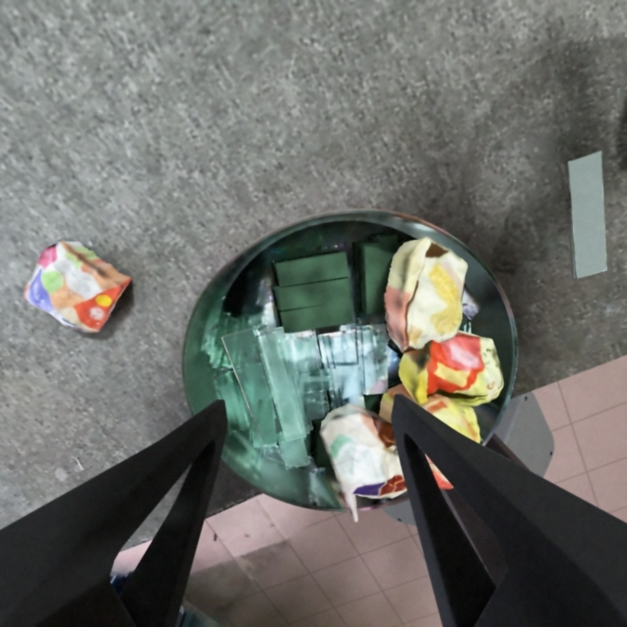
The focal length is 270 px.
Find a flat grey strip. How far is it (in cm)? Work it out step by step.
Pixel: (585, 247)
Endpoints: (584, 156), (591, 274)
Size in the image = sqrt((591 - 584)**2 + (274 - 156)**2) = 118 px
Actual size ~ 9.6 cm
Depth = focal length * actual size / size in the image = 270 * 9.6 / 118 = 22.0 cm
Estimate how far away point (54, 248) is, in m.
0.206
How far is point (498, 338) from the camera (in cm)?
18.9
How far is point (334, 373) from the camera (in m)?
0.204
